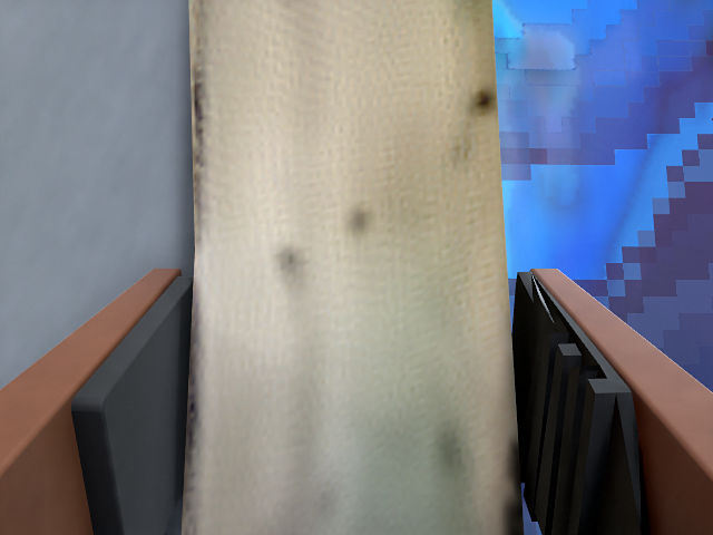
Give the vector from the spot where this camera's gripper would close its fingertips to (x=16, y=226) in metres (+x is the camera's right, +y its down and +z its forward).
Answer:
(-0.064, -0.021, 0.018)

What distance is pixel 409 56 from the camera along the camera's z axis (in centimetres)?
8.1

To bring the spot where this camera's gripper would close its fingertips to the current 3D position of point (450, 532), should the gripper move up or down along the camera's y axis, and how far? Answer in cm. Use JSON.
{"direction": "down", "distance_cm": 2.1}

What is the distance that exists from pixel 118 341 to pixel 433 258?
0.134 feet

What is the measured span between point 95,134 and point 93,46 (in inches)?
0.70

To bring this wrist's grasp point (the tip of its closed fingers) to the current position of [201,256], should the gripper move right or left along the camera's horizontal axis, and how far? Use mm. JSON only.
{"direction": "left", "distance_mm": 21}

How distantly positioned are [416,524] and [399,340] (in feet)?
0.078

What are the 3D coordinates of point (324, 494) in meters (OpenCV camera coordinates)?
(-0.004, 0.029, 0.075)

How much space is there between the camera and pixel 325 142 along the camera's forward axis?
80mm

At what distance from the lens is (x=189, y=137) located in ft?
0.368

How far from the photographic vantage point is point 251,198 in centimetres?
7.9

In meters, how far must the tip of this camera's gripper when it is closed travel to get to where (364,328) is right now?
0.015

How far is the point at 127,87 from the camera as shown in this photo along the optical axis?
113 millimetres

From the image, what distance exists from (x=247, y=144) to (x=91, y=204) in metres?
0.047

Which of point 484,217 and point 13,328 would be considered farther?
point 13,328

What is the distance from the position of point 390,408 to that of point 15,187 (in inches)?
3.32

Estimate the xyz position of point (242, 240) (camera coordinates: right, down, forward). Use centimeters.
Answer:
(-1.5, -0.4, 7.8)

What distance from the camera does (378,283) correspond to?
0.256 feet

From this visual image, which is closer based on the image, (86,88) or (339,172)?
(339,172)

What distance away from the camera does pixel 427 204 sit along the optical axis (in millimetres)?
79

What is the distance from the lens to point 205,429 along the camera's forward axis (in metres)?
0.075

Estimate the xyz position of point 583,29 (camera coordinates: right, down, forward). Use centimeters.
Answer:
(4.4, -4.7, 11.4)

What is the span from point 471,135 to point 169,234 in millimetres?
61

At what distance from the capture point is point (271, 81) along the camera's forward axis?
80 millimetres
